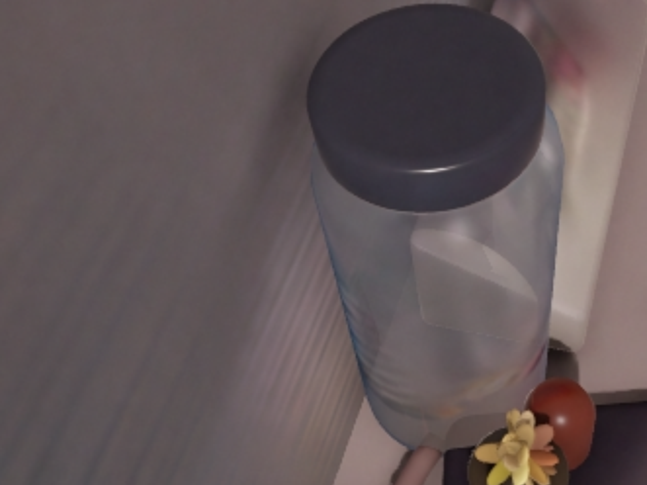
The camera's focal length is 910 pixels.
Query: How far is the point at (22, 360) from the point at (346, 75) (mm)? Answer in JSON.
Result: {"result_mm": 127}
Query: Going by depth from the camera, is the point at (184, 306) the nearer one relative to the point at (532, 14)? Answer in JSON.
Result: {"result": true}
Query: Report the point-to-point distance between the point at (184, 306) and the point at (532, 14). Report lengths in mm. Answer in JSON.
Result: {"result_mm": 288}
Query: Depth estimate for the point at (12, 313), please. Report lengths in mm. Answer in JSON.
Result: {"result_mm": 172}
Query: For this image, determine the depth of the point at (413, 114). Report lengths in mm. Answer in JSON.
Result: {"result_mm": 249}
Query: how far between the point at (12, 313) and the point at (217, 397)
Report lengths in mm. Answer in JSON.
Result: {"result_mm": 100}
